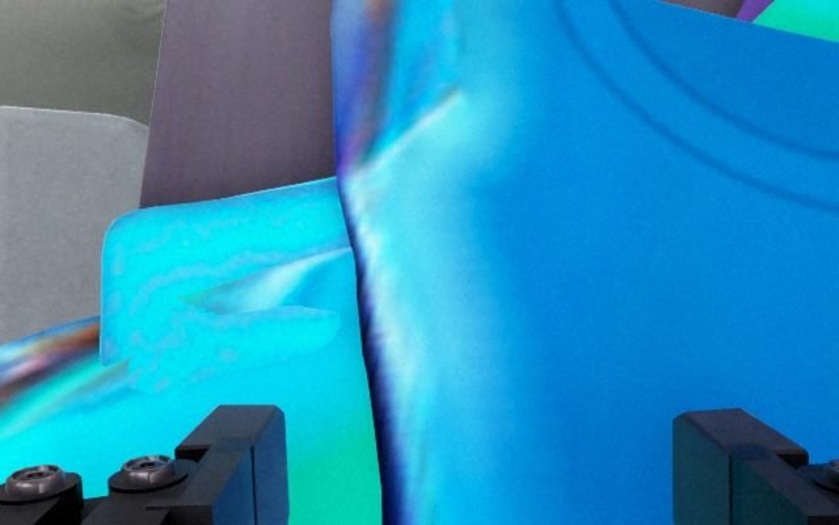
distance from fingertips to the point at x=472, y=95 ... 10.1 centimeters
distance from fingertips to the point at x=561, y=444 ... 5.3 centimeters
the point at x=527, y=461 observed depth ... 15.0 centimeters
the point at x=527, y=461 left or right of hand ... right
